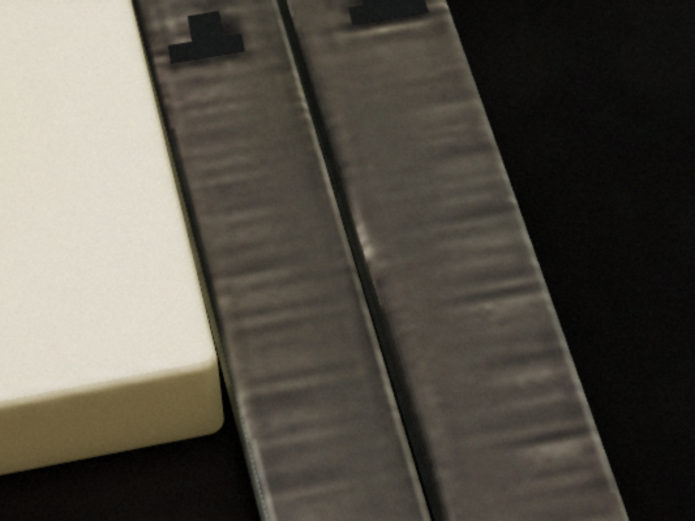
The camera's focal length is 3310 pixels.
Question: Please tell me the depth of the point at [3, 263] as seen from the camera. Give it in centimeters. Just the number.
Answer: 58.5

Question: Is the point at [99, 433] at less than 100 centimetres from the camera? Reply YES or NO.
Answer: YES.

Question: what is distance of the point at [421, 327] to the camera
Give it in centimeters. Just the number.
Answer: 57.9

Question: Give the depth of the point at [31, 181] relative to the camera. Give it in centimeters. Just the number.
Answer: 59.9

